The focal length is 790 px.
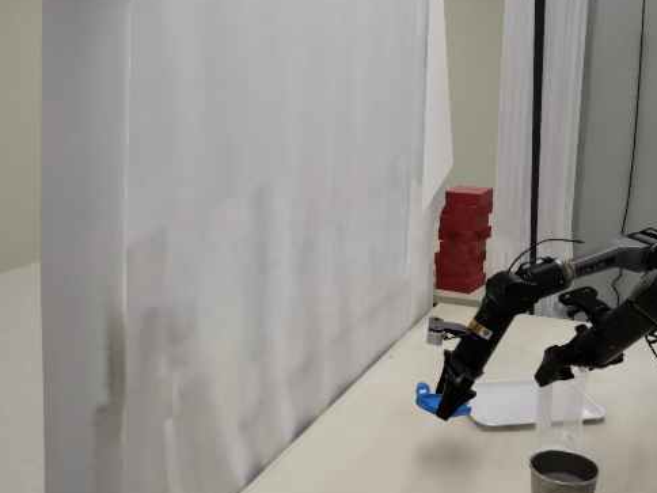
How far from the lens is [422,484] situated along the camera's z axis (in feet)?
4.16

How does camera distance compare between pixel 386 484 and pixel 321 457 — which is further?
pixel 321 457

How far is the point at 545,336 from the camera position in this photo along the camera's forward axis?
6.332 ft

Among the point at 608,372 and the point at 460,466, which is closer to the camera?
the point at 460,466

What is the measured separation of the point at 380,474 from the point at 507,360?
58.7 cm

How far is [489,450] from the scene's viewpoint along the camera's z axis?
1.38 metres

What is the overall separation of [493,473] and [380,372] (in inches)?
17.59

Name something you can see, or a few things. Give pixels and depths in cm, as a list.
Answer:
- silver metal cup (566, 485): 99.8 cm
- blue lid (432, 399): 136.2 cm

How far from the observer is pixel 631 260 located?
1.29 meters

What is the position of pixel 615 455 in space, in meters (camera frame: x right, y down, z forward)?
(0.495, 0.360, 1.360)

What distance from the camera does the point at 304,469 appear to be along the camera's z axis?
131.3 cm

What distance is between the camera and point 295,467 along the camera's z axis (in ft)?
4.32

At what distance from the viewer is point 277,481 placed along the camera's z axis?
127.6 centimetres

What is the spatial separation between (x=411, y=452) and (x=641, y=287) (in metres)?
0.50

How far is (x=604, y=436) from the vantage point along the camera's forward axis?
1427mm

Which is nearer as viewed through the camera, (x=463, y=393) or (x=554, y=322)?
(x=463, y=393)

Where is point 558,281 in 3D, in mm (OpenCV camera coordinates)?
(373, 57, 1278)

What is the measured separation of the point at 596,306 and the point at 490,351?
0.624ft
